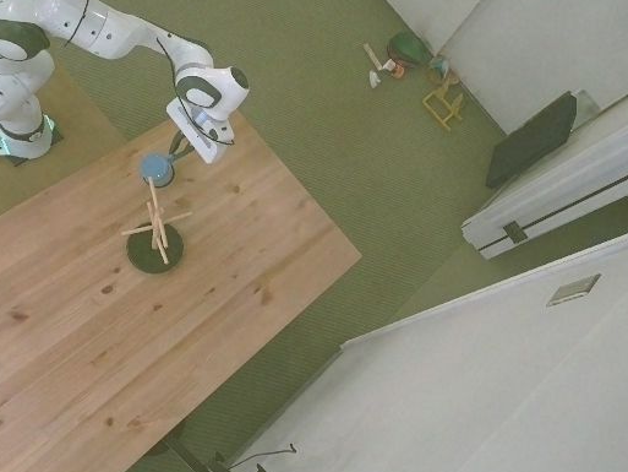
the blue mug at (159, 162) observed depth	1.59 metres
the mug tree at (156, 237) distance from lens	1.53 metres
sensor-to-point (457, 222) distance	2.92 metres
